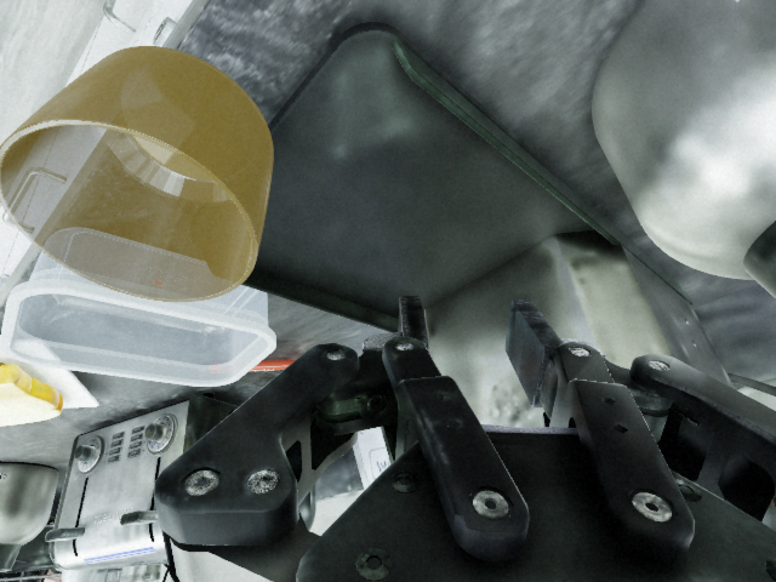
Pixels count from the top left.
Your fingertips get to the brown translucent cup at (167, 182) if you move the hand 0.163 metres to the left, 0.031 metres up and 0.132 metres forward.
The fingertips lie closer to one of pixel (267, 55) and pixel (720, 165): pixel (720, 165).
For the arm to point straight at pixel (376, 45), its up/down shift in the gripper's own frame is 0.102 metres up.
Pixel (376, 45) sits 0.226 metres from the camera.
Relative to the jaws, the side-to-side position of pixel (376, 45) is 0.033 metres to the left.
